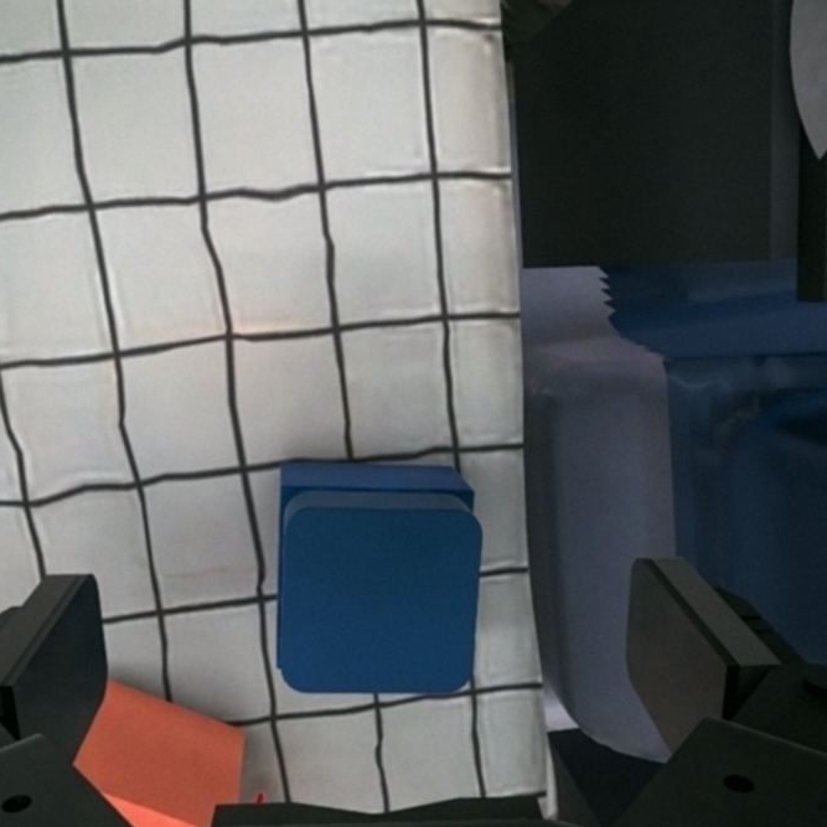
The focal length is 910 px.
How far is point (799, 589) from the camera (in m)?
0.422
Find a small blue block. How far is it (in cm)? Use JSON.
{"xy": [382, 532], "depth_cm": 26.5}
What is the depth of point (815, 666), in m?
0.105
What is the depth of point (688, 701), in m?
0.121
